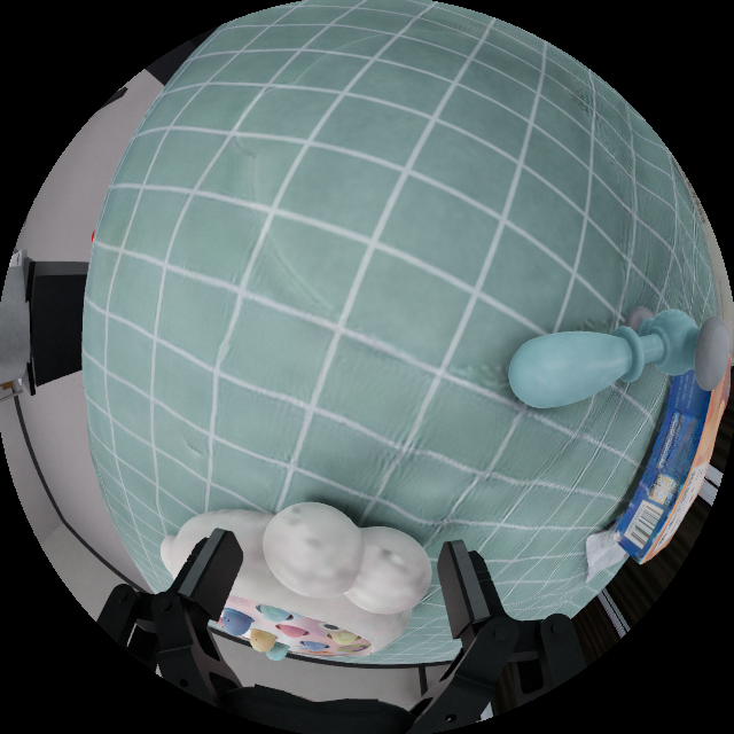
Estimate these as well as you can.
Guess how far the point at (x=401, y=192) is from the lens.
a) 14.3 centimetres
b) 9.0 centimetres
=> b
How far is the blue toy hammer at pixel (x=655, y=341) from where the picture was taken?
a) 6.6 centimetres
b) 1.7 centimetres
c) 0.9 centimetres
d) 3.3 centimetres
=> a
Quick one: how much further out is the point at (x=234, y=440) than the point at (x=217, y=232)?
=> 2.6 centimetres
